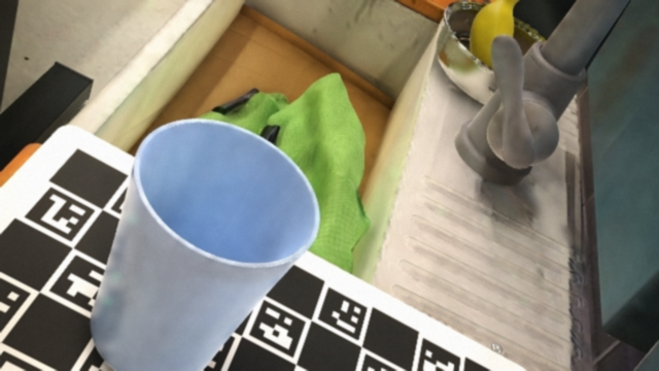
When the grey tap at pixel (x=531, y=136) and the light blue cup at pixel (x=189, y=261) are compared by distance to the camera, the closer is the light blue cup.
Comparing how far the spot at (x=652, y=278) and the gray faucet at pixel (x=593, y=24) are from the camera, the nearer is the spot at (x=652, y=278).
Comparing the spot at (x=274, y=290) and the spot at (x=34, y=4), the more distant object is the spot at (x=34, y=4).
